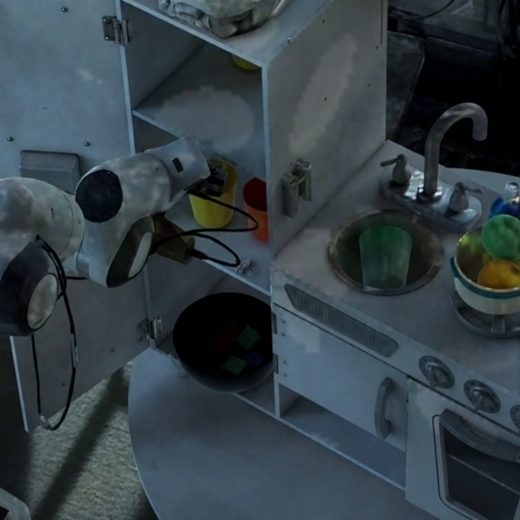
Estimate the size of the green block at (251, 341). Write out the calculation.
Actual size ≈ 4.3 cm
Edge pixels: (241, 332), (261, 350)
Apparent size = √((261 − 241)² + (350 − 332)²) = 27 px
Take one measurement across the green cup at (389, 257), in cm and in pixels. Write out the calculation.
Actual size ≈ 7.0 cm
Edge pixels: (361, 257), (409, 257)
Apparent size = 409 − 361 = 48 px
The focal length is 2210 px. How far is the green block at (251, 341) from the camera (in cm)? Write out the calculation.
Depth = focal length × actual size ÷ apparent size = 2210 × 4.3 ÷ 27 = 352.0 cm
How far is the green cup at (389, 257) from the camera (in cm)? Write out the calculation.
Depth = focal length × actual size ÷ apparent size = 2210 × 7.0 ÷ 48 = 322.3 cm
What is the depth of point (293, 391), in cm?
343.5
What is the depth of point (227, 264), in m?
3.058
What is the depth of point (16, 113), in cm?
319.6
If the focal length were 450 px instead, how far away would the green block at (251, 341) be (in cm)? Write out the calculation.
Depth = focal length × actual size ÷ apparent size = 450 × 4.3 ÷ 27 = 71.7 cm
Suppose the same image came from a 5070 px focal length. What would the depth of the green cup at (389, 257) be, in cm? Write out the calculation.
Depth = focal length × actual size ÷ apparent size = 5070 × 7.0 ÷ 48 = 739.4 cm
